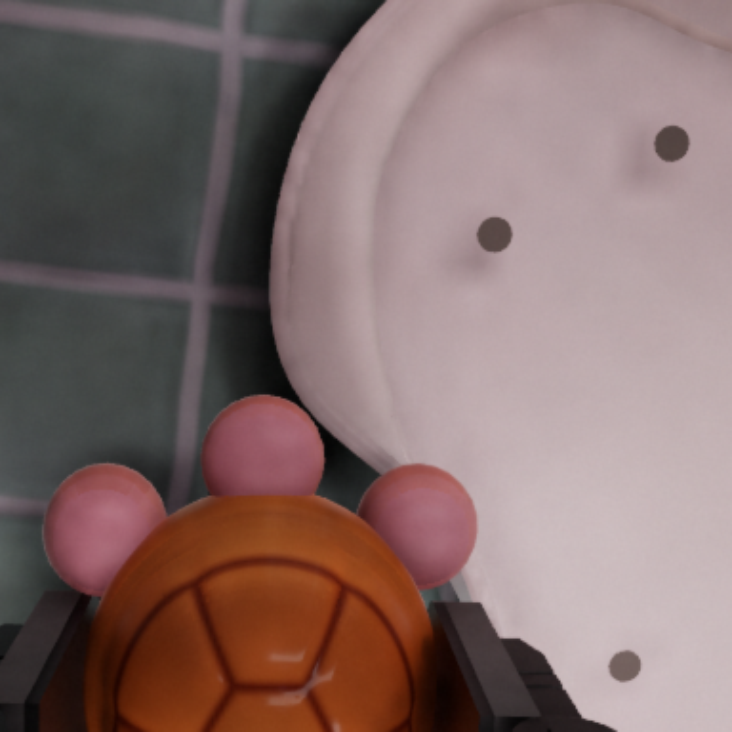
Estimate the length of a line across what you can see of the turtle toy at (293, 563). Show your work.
Physical size: about 5.5 cm
Opposite edges: (49, 563), (467, 563)
Size in pixels = 467 - 49 = 418 px
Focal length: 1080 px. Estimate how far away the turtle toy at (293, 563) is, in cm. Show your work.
Depth = focal length * physical size / size in pixels = 1080 * 5.5 / 418 = 14.2 cm
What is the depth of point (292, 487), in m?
0.139
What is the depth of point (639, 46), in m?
0.169
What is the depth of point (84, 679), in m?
0.139
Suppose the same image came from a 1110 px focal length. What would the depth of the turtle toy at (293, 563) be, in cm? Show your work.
Depth = focal length * physical size / size in pixels = 1110 * 5.5 / 418 = 14.6 cm
